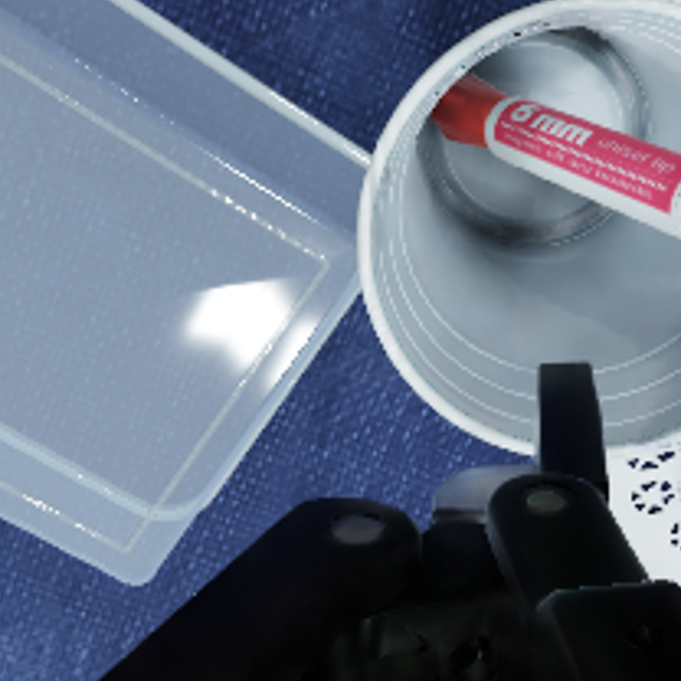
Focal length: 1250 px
1. distance from camera to the clear plastic container seen at [37, 165]?
1. 30.5 centimeters 2. 8.1 centimeters 3. 15.8 centimeters
1. 30.5 centimeters
2. Report the depth value at the spot at pixel [293, 44].
1. 22.6 centimeters 2. 14.6 centimeters 3. 34.9 centimeters 4. 9.4 centimeters
3. 34.9 centimeters
3. What is the distance between the camera and the spot at pixel [227, 31]?
1. 16.4 centimeters 2. 34.8 centimeters
2. 34.8 centimeters
